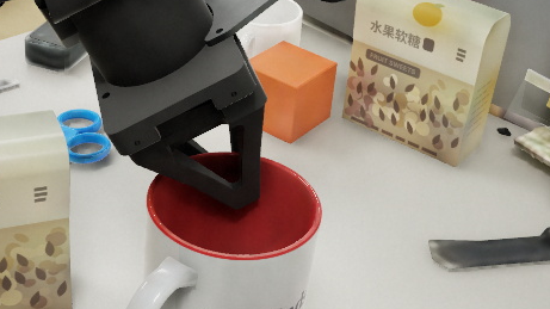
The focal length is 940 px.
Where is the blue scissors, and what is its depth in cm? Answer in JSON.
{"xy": [88, 137], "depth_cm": 65.3}
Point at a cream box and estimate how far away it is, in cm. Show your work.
Position in the image: (438, 67)
Edges: (352, 45), (492, 94)
Size in pixels = √((492 − 352)² + (94 − 45)²) = 148 px
Real size ≈ 10.5 cm
Depth = focal length × real size ÷ size in pixels = 940 × 10.5 ÷ 148 = 66.7 cm
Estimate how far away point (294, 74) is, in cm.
66.8
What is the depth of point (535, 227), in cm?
62.0
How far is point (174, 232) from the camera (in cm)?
48.2
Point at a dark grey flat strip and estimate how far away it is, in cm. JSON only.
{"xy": [457, 253], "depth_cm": 58.6}
